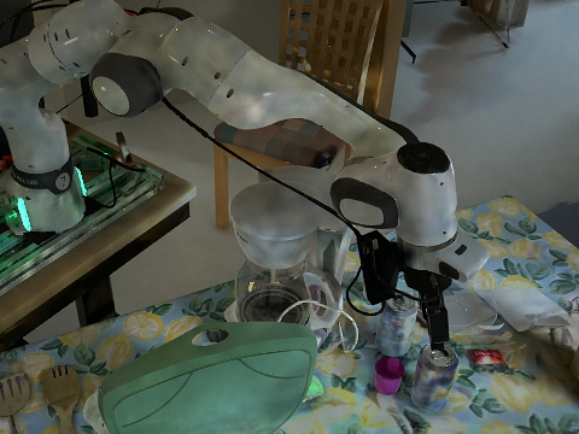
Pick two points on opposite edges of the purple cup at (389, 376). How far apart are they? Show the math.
Physical size ≈ 6.7 cm
Edges: (389, 356), (389, 395)
Size in pixels = 395 - 356 = 39 px
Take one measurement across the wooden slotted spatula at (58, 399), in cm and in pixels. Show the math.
Physical size ≈ 5.2 cm
Edges: (47, 399), (76, 399)
Size in pixels = 76 - 47 = 29 px
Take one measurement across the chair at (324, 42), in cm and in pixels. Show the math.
Physical size ≈ 35.3 cm
Edges: (280, 33), (371, 52)
Size in pixels = √((371 - 280)² + (52 - 33)²) = 93 px
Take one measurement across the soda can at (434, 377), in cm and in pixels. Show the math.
Physical size ≈ 6.4 cm
Edges: (415, 373), (453, 381)
Size in pixels = √((453 - 415)² + (381 - 373)²) = 39 px
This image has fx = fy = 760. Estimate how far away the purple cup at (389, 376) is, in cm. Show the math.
Distance from the camera = focal length · physical size / size in pixels = 760 · 6.7 / 39 = 130.6 cm
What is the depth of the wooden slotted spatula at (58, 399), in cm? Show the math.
Distance from the camera = focal length · physical size / size in pixels = 760 · 5.2 / 29 = 136.3 cm
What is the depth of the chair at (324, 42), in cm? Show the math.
Distance from the camera = focal length · physical size / size in pixels = 760 · 35.3 / 93 = 288.5 cm
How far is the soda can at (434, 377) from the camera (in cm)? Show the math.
Distance from the camera = focal length · physical size / size in pixels = 760 · 6.4 / 39 = 124.7 cm
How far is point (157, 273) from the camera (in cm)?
273.3
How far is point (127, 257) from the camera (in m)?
1.67
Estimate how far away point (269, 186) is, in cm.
134.1
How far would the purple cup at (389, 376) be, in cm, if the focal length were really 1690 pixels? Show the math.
Distance from the camera = focal length · physical size / size in pixels = 1690 · 6.7 / 39 = 290.3 cm
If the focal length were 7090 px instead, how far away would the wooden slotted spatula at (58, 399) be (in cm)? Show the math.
Distance from the camera = focal length · physical size / size in pixels = 7090 · 5.2 / 29 = 1271.3 cm
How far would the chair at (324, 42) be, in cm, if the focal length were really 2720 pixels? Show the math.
Distance from the camera = focal length · physical size / size in pixels = 2720 · 35.3 / 93 = 1032.4 cm
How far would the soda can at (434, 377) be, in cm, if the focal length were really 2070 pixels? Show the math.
Distance from the camera = focal length · physical size / size in pixels = 2070 · 6.4 / 39 = 339.7 cm
